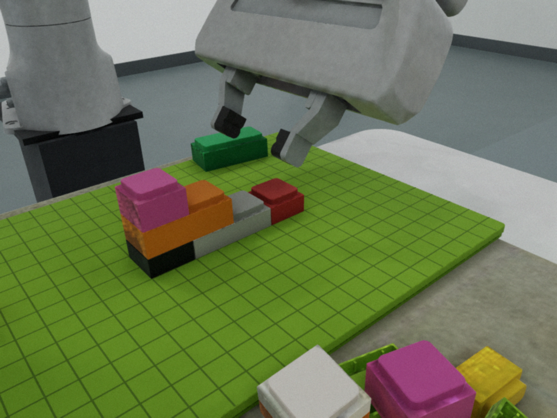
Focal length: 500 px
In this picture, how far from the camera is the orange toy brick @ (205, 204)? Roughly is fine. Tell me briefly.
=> 32 cm or so.
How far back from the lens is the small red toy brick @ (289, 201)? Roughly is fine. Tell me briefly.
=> Maybe 36 cm.
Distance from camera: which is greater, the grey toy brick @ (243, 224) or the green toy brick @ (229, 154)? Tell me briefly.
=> The green toy brick is further away.
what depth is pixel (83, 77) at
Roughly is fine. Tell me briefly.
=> Approximately 68 cm.
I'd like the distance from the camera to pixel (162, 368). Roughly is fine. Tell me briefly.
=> Approximately 24 cm.
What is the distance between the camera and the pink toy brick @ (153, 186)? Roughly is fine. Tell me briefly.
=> Its depth is about 29 cm.
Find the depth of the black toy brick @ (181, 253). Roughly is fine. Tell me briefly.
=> 32 cm or so.
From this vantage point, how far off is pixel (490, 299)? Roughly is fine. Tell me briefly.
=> Close to 30 cm.
